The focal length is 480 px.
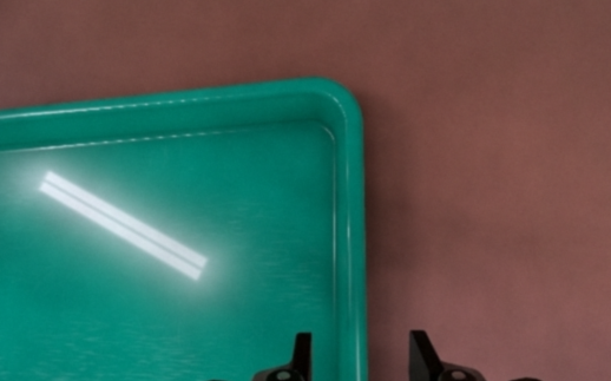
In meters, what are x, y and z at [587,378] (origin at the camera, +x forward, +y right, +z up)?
(0.248, 0.149, -0.099)

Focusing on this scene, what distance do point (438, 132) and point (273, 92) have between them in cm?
10.4

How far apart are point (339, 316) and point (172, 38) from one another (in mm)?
234

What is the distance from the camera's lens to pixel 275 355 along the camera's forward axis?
29.6cm

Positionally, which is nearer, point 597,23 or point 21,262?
point 597,23

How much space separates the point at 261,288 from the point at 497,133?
0.173 meters

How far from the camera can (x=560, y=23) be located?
27.8 cm

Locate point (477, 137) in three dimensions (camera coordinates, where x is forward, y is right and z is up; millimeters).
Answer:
(283, 103, 32)

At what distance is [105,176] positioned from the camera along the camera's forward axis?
353 millimetres

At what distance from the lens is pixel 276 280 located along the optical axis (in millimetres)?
303

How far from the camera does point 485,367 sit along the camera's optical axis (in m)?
0.263

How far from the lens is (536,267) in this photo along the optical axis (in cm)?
26.3

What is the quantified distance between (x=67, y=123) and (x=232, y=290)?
0.170 metres

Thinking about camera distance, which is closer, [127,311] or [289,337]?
[289,337]

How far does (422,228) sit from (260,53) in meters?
0.164

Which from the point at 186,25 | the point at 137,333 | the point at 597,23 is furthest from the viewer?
the point at 186,25

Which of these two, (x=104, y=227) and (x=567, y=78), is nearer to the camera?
(x=567, y=78)

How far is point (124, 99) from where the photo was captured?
32.5 centimetres

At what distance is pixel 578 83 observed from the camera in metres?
0.270

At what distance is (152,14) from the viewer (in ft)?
1.203

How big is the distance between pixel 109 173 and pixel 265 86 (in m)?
0.140

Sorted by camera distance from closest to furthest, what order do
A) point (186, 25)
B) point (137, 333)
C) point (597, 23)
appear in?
1. point (597, 23)
2. point (137, 333)
3. point (186, 25)

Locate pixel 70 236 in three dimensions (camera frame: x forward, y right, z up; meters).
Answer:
(0.354, -0.170, -0.033)
